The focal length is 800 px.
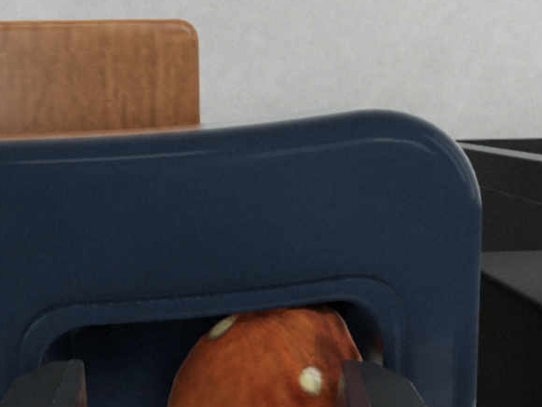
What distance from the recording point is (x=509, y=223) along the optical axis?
74.5 cm

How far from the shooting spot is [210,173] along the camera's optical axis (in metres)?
0.15

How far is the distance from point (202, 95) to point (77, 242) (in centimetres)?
72.8

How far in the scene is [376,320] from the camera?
163mm

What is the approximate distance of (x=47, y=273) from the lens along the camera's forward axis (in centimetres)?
15.4

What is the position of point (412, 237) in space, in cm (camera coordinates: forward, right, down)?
(16.2, 2.8, 0.7)

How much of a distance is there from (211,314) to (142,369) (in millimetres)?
42

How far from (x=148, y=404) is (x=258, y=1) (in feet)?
2.37

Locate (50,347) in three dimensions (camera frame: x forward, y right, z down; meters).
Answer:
(0.162, -0.046, 0.030)

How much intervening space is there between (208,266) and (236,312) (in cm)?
1.1

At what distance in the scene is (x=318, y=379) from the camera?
14.9 cm

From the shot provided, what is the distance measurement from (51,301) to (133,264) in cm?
1.8

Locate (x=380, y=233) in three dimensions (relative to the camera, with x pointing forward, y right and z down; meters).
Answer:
(0.161, 0.022, 0.006)

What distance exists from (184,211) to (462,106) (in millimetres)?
793

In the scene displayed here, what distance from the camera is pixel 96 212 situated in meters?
0.15

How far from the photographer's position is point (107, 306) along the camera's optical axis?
0.507 feet

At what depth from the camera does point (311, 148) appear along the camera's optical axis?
15.8 cm

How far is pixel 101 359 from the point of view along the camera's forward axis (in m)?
0.19
